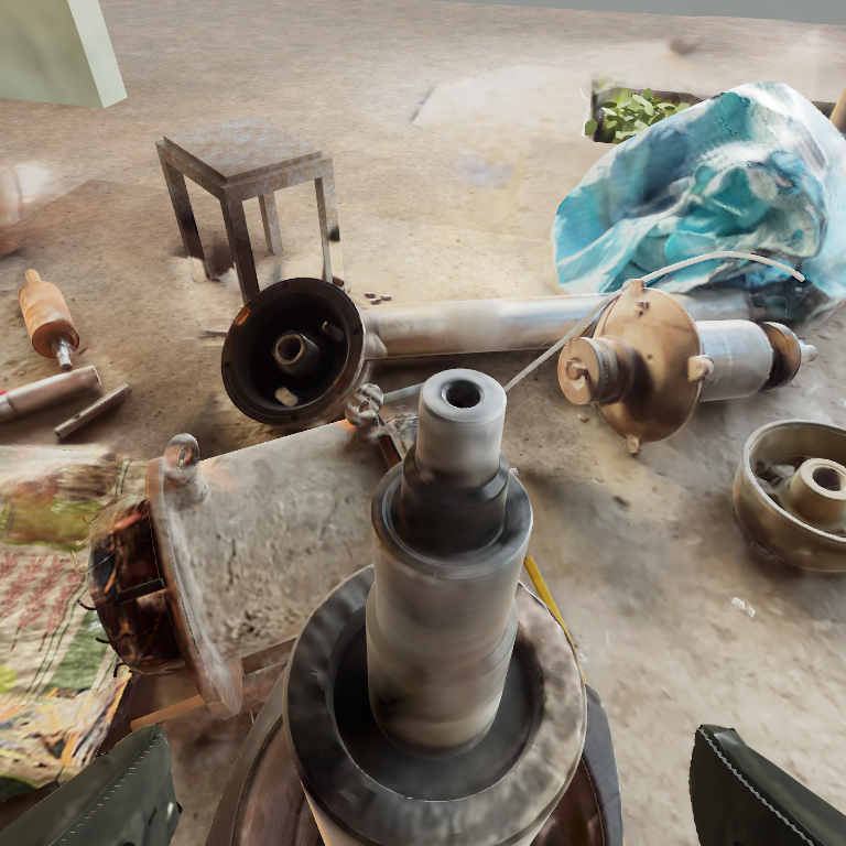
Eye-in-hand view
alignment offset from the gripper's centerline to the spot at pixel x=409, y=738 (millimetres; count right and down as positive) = -6, 75
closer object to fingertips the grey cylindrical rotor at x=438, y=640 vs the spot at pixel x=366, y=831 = grey cylindrical rotor at x=438, y=640
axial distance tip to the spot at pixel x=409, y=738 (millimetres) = 74
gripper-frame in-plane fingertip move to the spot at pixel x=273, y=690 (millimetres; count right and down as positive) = -98, 209
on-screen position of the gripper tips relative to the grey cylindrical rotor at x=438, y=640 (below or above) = below
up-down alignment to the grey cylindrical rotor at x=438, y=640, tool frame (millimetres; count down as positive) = 19
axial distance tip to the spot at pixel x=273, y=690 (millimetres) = 238
